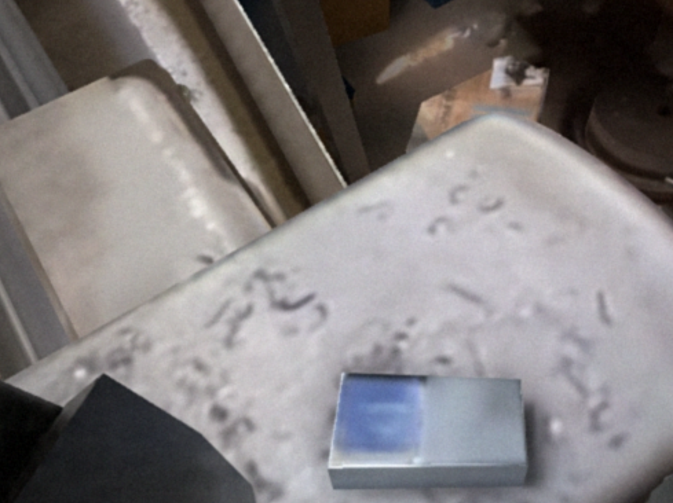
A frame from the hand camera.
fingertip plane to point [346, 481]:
3 cm.
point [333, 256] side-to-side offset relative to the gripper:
Left: 2 cm.
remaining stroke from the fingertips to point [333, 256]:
7 cm.
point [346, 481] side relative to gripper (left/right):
Left.
